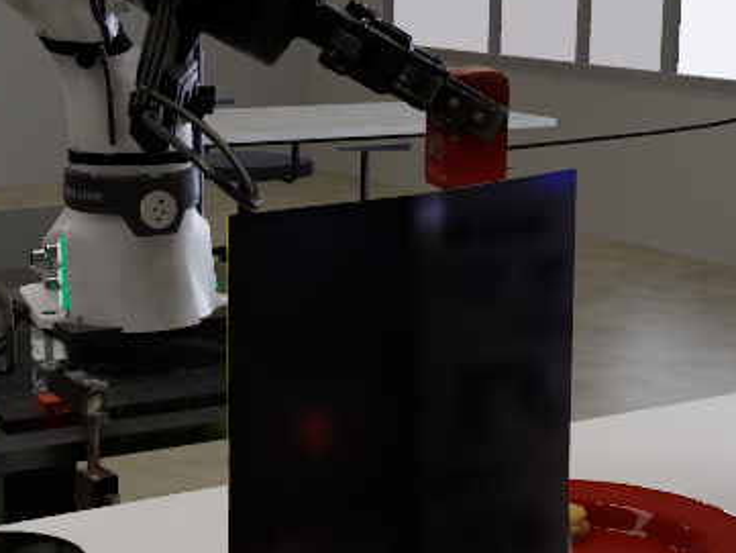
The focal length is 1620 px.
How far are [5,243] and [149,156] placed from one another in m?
0.779

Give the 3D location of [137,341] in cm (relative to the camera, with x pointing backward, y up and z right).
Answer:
(-145.6, -5.8, -20.6)

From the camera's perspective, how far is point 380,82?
86.4 cm

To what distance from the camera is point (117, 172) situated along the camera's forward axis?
1434mm

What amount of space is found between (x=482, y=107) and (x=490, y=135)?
0.062 ft

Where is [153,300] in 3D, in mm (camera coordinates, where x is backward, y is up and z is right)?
(-1453, -22, -191)

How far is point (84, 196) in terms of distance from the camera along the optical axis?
1.442 meters

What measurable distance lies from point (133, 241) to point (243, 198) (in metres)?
0.746

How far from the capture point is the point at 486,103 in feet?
2.951

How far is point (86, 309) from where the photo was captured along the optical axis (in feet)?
4.773

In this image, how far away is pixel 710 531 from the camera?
43.80 inches

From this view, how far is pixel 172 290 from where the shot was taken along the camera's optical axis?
4.798ft

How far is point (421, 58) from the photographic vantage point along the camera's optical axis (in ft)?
2.844

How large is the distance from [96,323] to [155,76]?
25.67 inches

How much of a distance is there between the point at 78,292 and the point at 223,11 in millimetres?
622

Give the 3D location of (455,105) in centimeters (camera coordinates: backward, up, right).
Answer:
(-89.2, 9.4, 4.8)

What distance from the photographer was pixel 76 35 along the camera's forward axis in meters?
1.410
